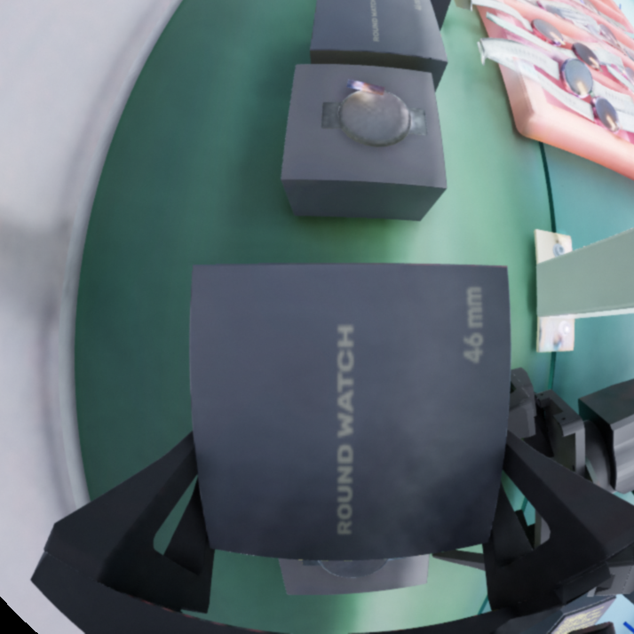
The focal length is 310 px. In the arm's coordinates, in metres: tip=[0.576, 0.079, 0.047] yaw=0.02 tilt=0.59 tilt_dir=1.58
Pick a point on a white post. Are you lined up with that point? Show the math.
White post: pixel (574, 290)
Spot straight below the gripper: (343, 380)
Error right in the image ≈ 0.145 m
Error up in the image ≈ 0.054 m
Image right, in the arm's axes = (cos(yaw), sin(yaw)) = (cos(0.02), sin(0.02)) = (1.000, 0.020)
Image up, in the arm's axes = (-sin(yaw), cos(yaw)) = (-0.020, 1.000)
Move = error right · image right + error up · image up = 0.145 · (1.000, 0.020) + 0.054 · (-0.020, 1.000) = (0.144, 0.057) m
Goal = tip + move = (0.576, 0.079) + (0.144, 0.057) = (0.720, 0.136) m
Length of the move = √(0.144² + 0.057²) = 0.155 m
Lined up (within 0.02 m)? 0.155 ≥ 0.02, so no
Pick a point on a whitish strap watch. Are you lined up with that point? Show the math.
Whitish strap watch: pixel (600, 112)
Spot straight below the gripper: (343, 380)
Error right in the image ≈ 0.267 m
Error up in the image ≈ 0.242 m
Image right, in the arm's axes = (cos(yaw), sin(yaw)) = (cos(0.02), sin(0.02)) = (1.000, 0.020)
Image up, in the arm's axes = (-sin(yaw), cos(yaw)) = (-0.020, 1.000)
Move = error right · image right + error up · image up = 0.267 · (1.000, 0.020) + 0.242 · (-0.020, 1.000) = (0.262, 0.247) m
Goal = tip + move = (0.576, 0.079) + (0.262, 0.247) = (0.838, 0.326) m
Length of the move = √(0.262² + 0.247²) = 0.360 m
Lined up (within 0.02 m)? 0.360 ≥ 0.02, so no
